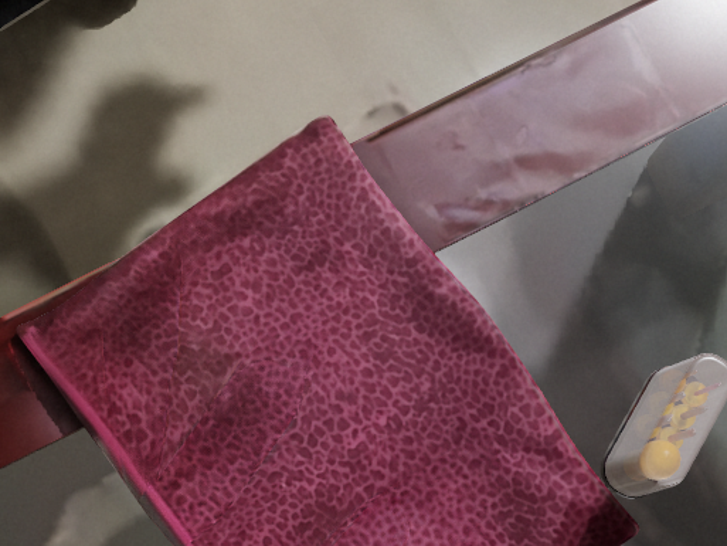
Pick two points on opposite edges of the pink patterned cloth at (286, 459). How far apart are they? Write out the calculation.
Physical span ≈ 27.2 cm
Endpoints: (170, 542), (488, 315)
Apparent span = √((488 - 170)² + (542 - 315)²) = 391 px
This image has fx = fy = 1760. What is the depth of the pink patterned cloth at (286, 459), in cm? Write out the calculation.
Distance = focal length · physical span / apparent span = 1760 · 27.2 / 391 = 122.4 cm
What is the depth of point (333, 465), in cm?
123.9
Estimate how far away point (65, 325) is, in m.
1.24
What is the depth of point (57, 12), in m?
2.09
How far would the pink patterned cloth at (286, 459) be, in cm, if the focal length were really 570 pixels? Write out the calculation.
Distance = focal length · physical span / apparent span = 570 · 27.2 / 391 = 39.7 cm
